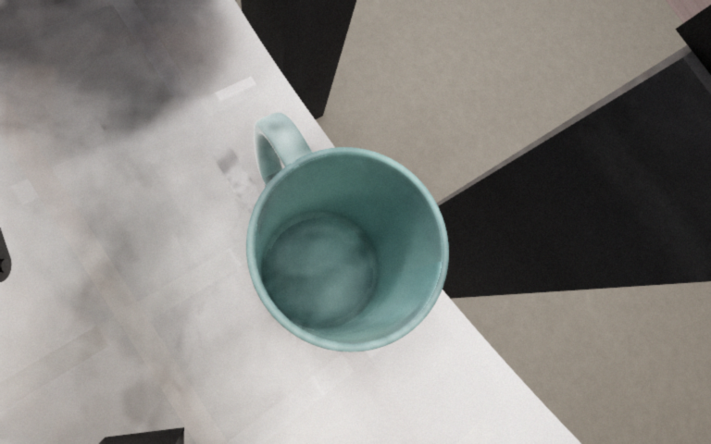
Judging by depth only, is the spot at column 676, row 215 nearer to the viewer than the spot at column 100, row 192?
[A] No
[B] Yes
A
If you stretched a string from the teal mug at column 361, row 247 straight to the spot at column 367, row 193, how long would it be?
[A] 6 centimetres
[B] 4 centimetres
A
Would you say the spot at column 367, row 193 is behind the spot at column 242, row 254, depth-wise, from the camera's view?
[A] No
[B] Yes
A
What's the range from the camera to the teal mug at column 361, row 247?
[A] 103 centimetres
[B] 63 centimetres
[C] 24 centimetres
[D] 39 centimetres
C
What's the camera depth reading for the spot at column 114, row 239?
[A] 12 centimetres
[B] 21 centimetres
B
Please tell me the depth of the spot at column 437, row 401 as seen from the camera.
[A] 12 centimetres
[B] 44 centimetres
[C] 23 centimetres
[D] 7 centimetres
C
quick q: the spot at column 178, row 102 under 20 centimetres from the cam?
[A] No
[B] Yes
A
